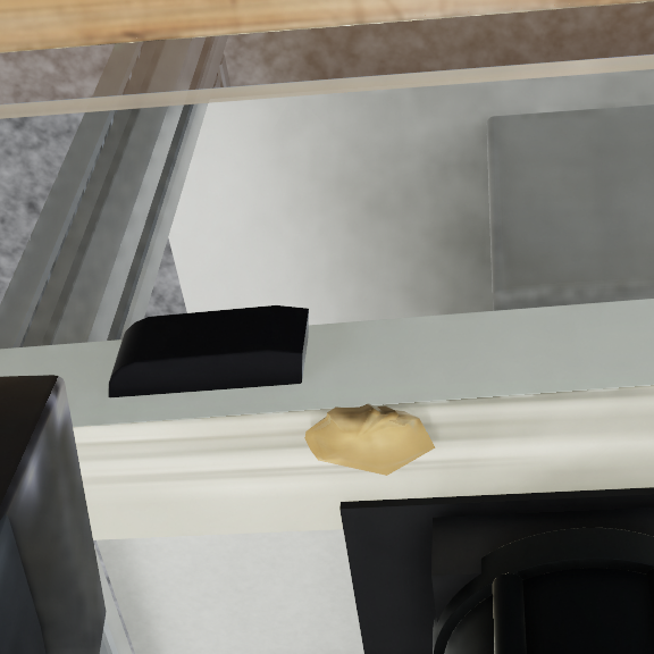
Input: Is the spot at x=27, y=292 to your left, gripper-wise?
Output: Yes.
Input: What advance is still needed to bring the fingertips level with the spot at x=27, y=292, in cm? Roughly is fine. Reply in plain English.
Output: About 34 cm.
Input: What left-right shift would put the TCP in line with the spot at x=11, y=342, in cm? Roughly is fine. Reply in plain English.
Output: Roughly 15 cm to the left for the spot at x=11, y=342.
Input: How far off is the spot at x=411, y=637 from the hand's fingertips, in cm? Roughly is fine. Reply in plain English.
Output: Distance is 36 cm.
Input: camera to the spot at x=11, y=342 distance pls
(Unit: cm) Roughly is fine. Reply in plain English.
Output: 48 cm from the camera.
